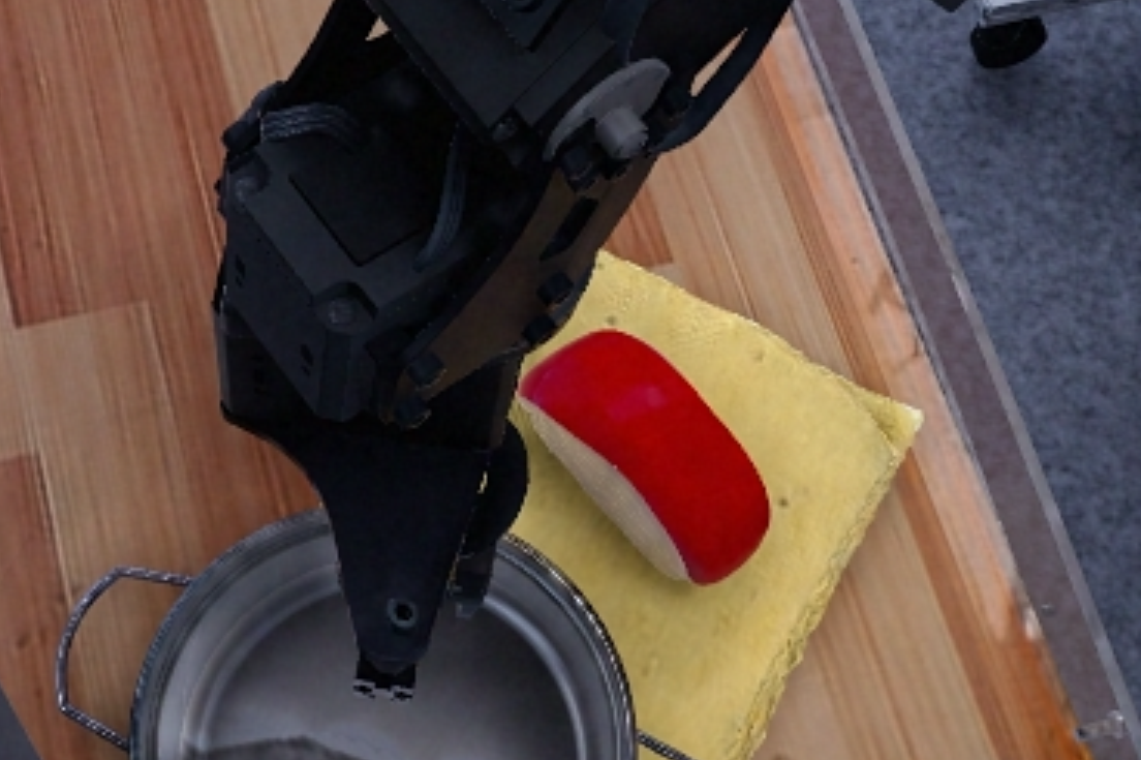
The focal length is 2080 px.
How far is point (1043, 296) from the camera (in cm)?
115.9
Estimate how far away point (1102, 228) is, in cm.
117.8
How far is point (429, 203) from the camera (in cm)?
27.6
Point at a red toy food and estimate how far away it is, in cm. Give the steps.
Position in the image: (627, 389)
Edge pixels: (562, 347), (744, 562)
Size in pixels = √((744 − 562)² + (562 − 347)²) = 282 px
Actual size ≈ 5.9 cm
Depth = focal length × actual size ÷ size in pixels = 2080 × 5.9 ÷ 282 = 43.5 cm
